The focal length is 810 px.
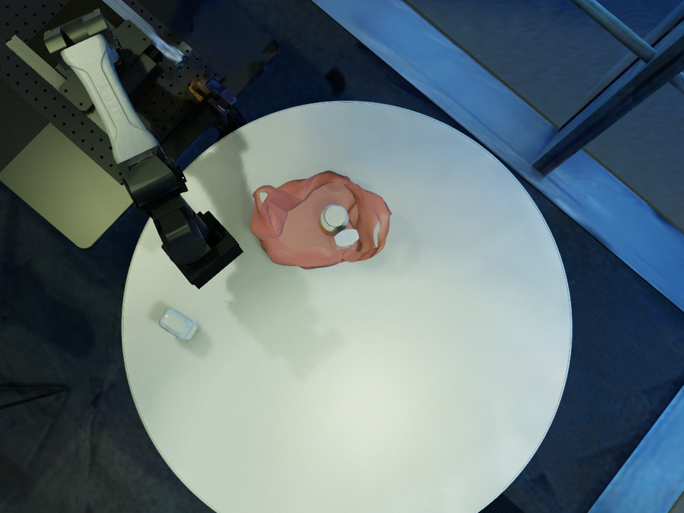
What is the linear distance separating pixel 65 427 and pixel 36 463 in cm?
14.0

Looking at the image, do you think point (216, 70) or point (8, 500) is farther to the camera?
point (8, 500)

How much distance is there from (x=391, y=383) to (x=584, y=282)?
1362mm

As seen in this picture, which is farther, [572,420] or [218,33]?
[572,420]

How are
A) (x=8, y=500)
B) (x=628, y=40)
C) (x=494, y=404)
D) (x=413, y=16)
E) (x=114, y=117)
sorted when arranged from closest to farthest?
(x=114, y=117), (x=494, y=404), (x=628, y=40), (x=8, y=500), (x=413, y=16)

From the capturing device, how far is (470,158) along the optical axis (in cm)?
167.1

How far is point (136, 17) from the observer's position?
1.638 metres

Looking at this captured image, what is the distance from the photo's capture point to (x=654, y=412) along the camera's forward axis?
2.698m

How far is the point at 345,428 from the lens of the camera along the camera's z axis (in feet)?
5.229

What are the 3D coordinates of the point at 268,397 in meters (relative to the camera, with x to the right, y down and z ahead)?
(-0.145, 0.278, 1.590)

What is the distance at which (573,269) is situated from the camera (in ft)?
9.022

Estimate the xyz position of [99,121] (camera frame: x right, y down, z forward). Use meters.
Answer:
(-0.483, -0.268, 1.604)

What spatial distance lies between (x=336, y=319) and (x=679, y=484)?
5.453ft

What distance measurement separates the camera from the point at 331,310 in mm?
1617

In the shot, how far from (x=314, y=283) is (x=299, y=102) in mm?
1295

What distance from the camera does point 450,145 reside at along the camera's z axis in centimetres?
167.1

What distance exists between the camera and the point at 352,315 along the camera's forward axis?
1619mm
